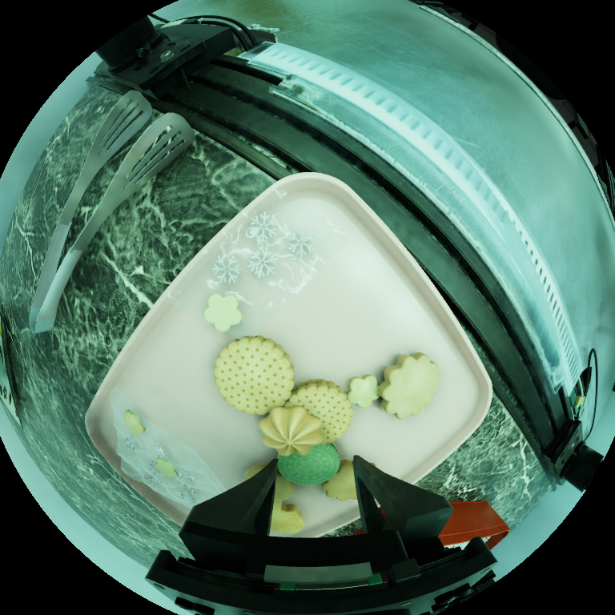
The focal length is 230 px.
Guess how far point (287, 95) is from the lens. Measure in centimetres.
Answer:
11.8cm.
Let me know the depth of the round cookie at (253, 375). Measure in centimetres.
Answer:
11.8cm.
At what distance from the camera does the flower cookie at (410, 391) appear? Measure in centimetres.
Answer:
12.0cm.
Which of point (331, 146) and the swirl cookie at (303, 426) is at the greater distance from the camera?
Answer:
Point (331, 146).
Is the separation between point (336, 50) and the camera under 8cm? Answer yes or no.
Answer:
No.
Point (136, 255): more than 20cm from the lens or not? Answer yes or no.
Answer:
No.
